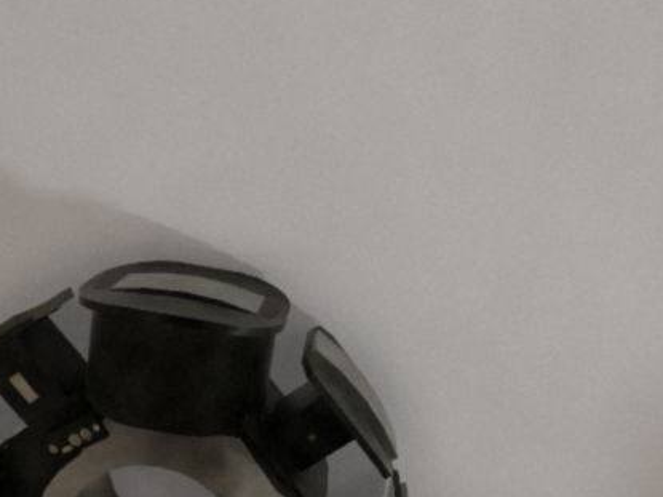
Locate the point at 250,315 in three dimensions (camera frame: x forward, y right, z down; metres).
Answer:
(0.090, -0.012, 0.010)

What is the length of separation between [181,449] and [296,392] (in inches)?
0.81

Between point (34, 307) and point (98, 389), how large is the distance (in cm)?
1.7

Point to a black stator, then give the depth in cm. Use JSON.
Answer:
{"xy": [187, 363], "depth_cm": 8.4}

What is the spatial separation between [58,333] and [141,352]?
0.084 feet

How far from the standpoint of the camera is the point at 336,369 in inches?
3.63

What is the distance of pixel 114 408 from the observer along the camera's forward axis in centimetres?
8.7

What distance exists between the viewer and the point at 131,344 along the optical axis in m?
0.084

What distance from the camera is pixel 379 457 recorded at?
88 mm

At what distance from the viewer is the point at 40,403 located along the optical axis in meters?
0.094

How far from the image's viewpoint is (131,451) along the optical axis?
9.3cm

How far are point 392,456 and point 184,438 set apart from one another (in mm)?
33

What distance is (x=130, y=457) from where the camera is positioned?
93 millimetres

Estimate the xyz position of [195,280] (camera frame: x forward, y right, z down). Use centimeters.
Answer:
(9.6, -2.2, 0.5)

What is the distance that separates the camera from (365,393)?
95 millimetres
